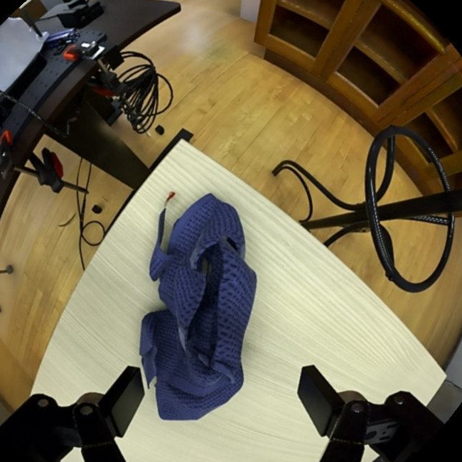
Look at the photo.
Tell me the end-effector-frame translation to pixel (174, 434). left: 7.1 centimetres; down: 23.2 centimetres; forward: 12.5 centimetres
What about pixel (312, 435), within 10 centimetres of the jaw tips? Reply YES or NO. NO
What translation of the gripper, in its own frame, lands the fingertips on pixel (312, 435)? right: 16.6 centimetres; down: 27.2 centimetres; forward: 12.8 centimetres
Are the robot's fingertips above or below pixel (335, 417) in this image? above
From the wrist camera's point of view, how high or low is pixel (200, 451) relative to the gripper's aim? down: 28.6 centimetres
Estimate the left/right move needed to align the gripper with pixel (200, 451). left: 3.1 centimetres
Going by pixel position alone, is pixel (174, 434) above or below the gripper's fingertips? below
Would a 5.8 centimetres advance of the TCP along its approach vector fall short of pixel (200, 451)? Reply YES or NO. YES
